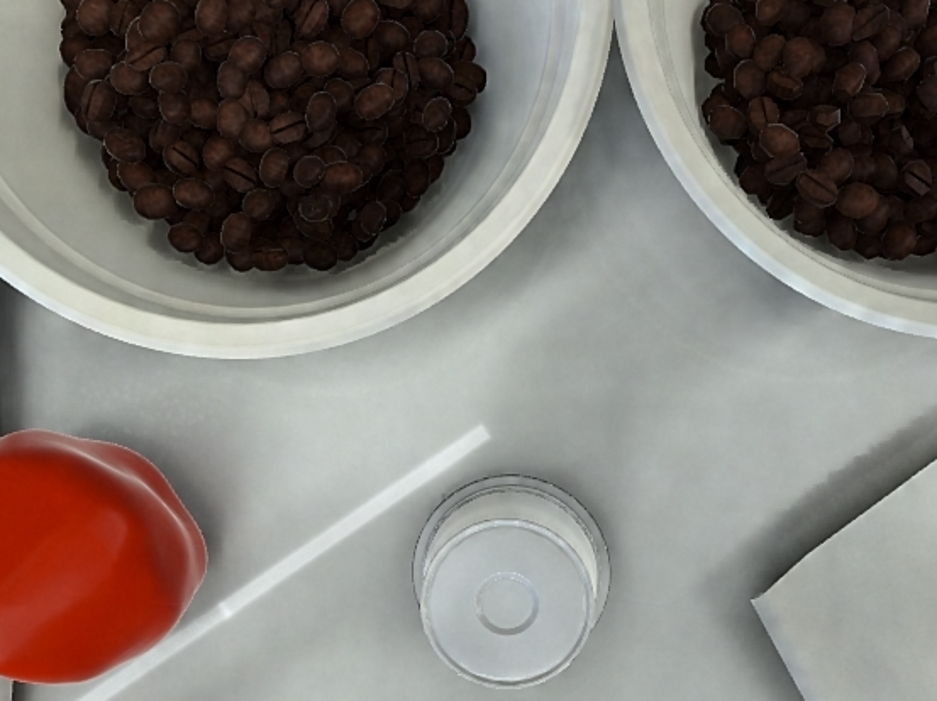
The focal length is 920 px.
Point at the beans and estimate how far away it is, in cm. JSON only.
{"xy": [766, 166], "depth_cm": 22.1}
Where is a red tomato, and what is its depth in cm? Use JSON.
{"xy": [11, 552], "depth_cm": 18.8}
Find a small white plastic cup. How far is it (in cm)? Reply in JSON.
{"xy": [510, 559], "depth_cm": 19.5}
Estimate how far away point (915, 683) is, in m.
0.230
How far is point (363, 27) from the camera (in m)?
0.222
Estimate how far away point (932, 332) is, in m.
0.192
